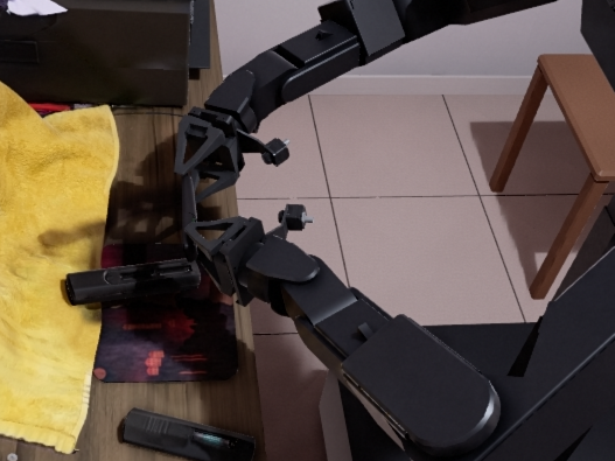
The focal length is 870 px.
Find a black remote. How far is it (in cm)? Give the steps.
Position in the image: (173, 277)
Edges: (65, 290), (199, 273)
Span in pixels = √((199 - 65)² + (290 - 273)²) = 135 px
True span ≈ 18.7 cm
Distance from the camera = focal length · true span / span in pixels = 870 · 18.7 / 135 = 120.5 cm
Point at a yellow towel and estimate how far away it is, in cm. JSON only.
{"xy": [9, 204], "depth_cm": 124.9}
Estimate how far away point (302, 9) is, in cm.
245.9
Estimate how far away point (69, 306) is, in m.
1.159
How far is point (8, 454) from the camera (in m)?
1.048
